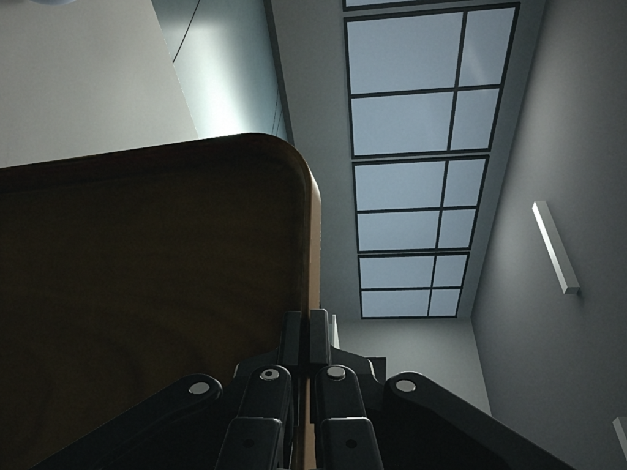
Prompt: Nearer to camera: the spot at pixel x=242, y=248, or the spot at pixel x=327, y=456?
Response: spot at pixel x=327, y=456

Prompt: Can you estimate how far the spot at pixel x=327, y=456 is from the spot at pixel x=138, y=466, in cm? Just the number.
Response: 4.5

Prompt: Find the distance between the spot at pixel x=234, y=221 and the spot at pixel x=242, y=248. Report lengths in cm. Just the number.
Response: 1.5

